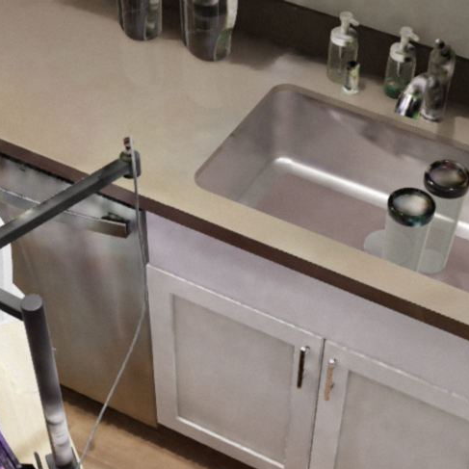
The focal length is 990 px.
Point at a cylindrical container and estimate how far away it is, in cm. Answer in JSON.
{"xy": [409, 214], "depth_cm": 193.7}
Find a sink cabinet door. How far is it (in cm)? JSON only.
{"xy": [408, 429], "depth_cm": 208.7}
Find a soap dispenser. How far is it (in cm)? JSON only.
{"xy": [341, 44], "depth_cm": 218.2}
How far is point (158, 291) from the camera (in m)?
2.168
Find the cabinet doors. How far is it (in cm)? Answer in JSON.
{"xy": [269, 400], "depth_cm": 226.0}
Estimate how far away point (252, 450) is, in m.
2.437
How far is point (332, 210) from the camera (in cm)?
229.0
